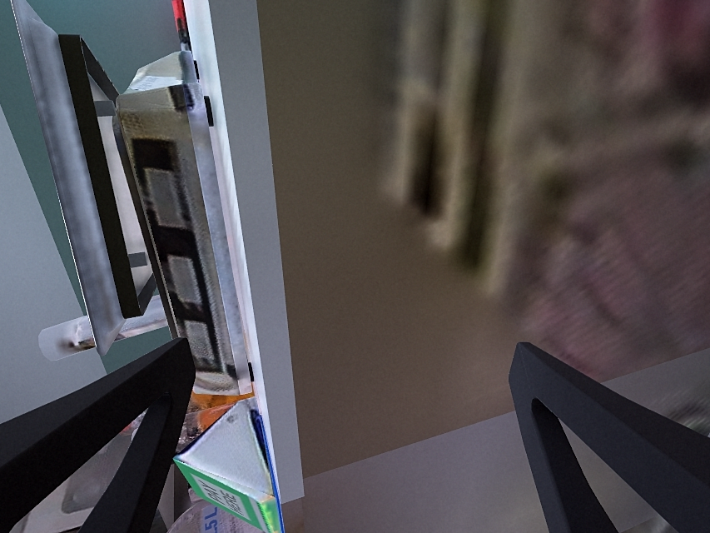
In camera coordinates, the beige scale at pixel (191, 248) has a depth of 39.4 centimetres.
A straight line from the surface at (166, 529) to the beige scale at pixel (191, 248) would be 52.0 centimetres long.
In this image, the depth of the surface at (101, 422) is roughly 7.5 centimetres.
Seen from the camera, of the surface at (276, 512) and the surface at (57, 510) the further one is the surface at (57, 510).
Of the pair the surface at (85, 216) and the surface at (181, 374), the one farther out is the surface at (85, 216).
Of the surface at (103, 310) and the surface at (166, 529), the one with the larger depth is the surface at (166, 529).
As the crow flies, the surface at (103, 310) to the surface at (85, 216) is 6.8 centimetres.
